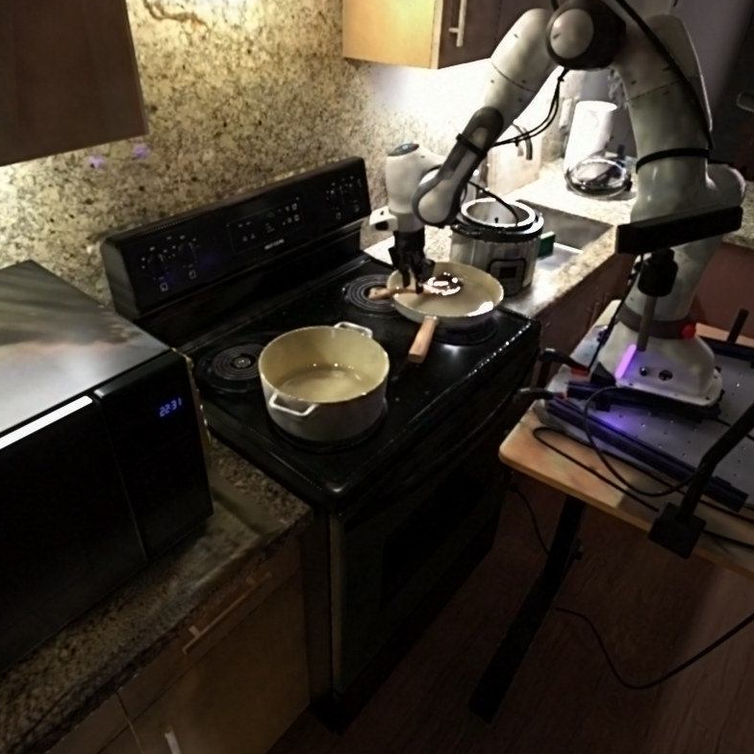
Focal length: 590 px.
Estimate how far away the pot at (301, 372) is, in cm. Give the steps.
Actual span ≈ 24.4 cm
Edges: (264, 395), (388, 370)
Apparent span = √((388 - 264)² + (395 - 370)²) = 126 px
Depth = focal length · actual span / apparent span = 590 · 24.4 / 126 = 114.3 cm
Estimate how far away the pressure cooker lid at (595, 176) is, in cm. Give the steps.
Actual span ≈ 24.9 cm
Edges: (566, 176), (631, 176)
Apparent span = 631 - 566 = 65 px
Depth = focal length · actual span / apparent span = 590 · 24.9 / 65 = 226.0 cm
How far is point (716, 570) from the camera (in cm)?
194.8
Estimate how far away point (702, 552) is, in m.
0.897
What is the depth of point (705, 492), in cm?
95.5
